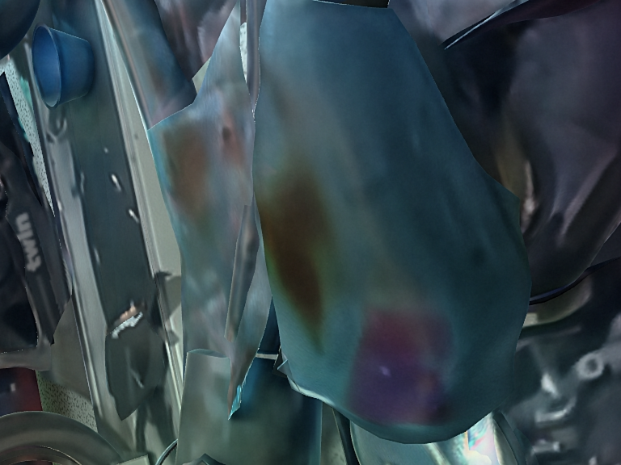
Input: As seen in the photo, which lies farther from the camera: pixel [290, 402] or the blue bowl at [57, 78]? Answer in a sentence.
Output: The blue bowl at [57, 78] is further.
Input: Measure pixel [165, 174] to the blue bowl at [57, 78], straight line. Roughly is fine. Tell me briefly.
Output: About 168 centimetres, straight-line.
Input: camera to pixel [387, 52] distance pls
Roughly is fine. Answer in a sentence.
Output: The camera is 19 centimetres from pixel [387, 52].
